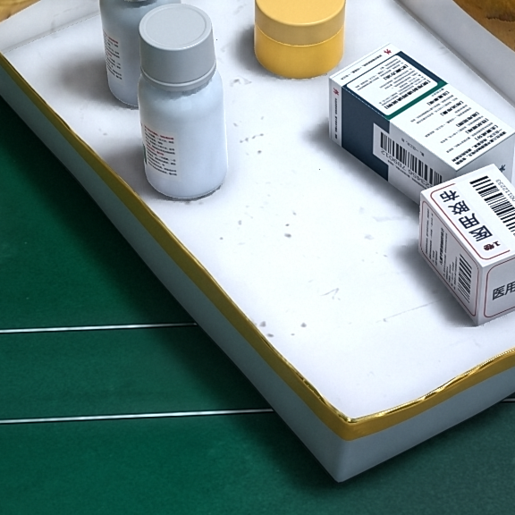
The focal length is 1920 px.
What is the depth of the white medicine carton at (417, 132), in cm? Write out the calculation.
True span ≈ 4.8 cm
Opposite edges: (385, 179), (450, 85)
Span in pixels = √((450 − 385)² + (179 − 85)²) = 114 px
Depth = focal length × true span / span in pixels = 1920 × 4.8 / 114 = 80.8 cm
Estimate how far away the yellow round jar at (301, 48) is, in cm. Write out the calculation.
True span ≈ 4.0 cm
Opposite edges: (255, 48), (344, 49)
Span in pixels = √((344 − 255)² + (49 − 48)²) = 89 px
Depth = focal length × true span / span in pixels = 1920 × 4.0 / 89 = 86.3 cm
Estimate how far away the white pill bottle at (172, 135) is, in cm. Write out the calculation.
True span ≈ 3.4 cm
Opposite edges: (142, 138), (226, 132)
Span in pixels = √((226 − 142)² + (138 − 132)²) = 84 px
Depth = focal length × true span / span in pixels = 1920 × 3.4 / 84 = 77.7 cm
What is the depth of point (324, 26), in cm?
83.4
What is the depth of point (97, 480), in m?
0.705
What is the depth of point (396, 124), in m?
0.782
